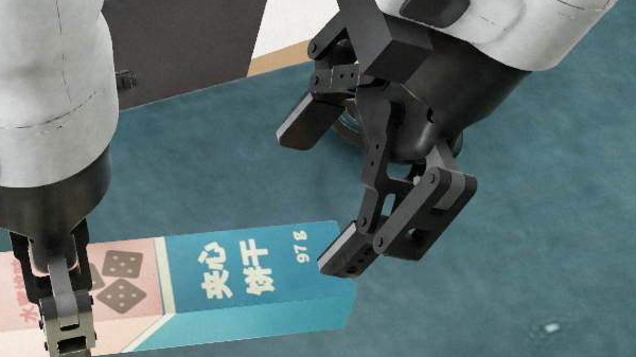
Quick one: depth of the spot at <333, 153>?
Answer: 5.1 ft
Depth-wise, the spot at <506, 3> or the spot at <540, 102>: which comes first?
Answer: The spot at <506, 3>
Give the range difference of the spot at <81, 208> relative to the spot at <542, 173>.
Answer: -1.5 ft
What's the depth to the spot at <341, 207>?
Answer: 5.0 ft
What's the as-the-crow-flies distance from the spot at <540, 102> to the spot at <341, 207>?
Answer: 0.6 ft
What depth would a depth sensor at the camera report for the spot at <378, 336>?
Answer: 4.8 ft
